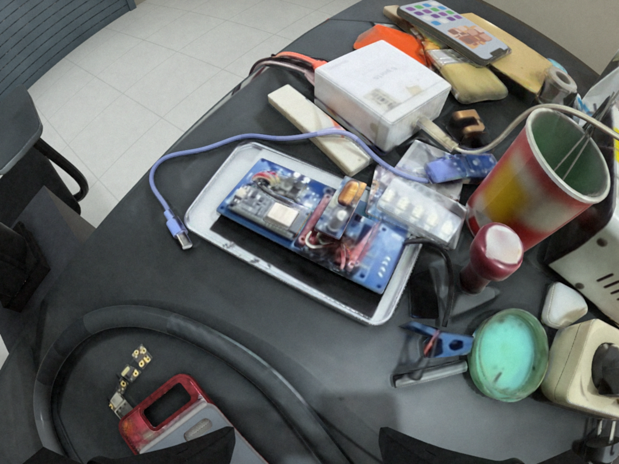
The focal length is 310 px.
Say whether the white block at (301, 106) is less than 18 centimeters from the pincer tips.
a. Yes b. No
b.

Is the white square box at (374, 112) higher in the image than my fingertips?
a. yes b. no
a.

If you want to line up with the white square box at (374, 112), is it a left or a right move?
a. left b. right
b.

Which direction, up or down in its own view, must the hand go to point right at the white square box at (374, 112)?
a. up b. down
a.

